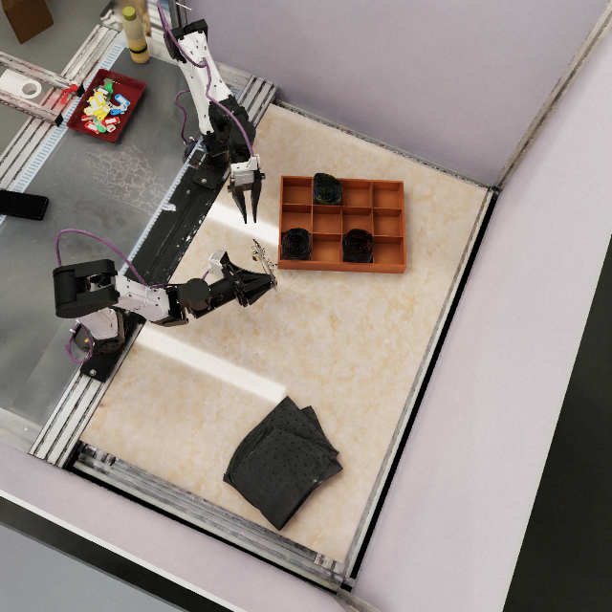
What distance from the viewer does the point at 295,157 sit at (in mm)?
1868

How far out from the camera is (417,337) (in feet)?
5.56

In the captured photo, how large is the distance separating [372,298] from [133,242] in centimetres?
67.0

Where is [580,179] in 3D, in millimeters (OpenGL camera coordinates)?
(440, 203, -1019)

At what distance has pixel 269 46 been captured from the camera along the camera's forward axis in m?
1.82

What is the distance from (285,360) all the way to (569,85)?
0.94 meters

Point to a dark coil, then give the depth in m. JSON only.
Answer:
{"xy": [362, 244], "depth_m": 1.713}

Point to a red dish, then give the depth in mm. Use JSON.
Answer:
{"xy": [129, 93], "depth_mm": 1909}

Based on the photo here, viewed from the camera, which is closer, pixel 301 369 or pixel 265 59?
pixel 301 369

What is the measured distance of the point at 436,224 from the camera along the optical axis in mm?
1816

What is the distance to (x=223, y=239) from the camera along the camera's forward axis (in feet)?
5.78

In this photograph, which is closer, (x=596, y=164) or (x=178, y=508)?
(x=596, y=164)

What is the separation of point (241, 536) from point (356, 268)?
74.5 centimetres

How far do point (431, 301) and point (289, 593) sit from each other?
3.009 ft

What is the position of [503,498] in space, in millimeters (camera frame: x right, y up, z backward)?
(229, -224, -739)

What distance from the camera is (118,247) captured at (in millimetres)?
1733

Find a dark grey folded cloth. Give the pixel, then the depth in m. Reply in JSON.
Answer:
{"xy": [282, 454], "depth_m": 1.522}

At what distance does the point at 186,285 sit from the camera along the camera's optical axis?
139.7 centimetres

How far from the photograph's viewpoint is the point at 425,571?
3.099ft

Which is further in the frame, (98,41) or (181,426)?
(98,41)
